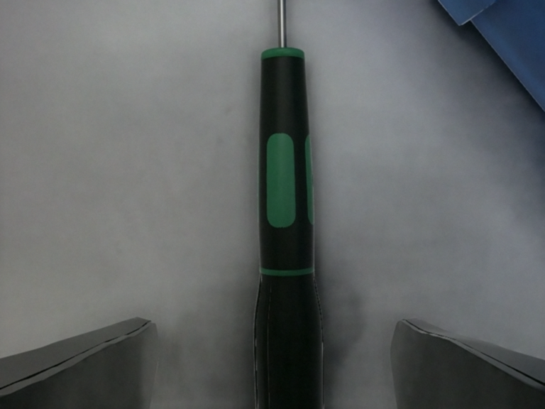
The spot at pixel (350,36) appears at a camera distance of 0.120 m.
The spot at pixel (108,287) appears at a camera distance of 0.127 m.
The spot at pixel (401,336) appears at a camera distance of 0.104 m.
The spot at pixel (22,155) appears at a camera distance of 0.124 m.
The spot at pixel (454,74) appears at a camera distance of 0.121 m.
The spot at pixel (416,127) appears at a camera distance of 0.122 m.
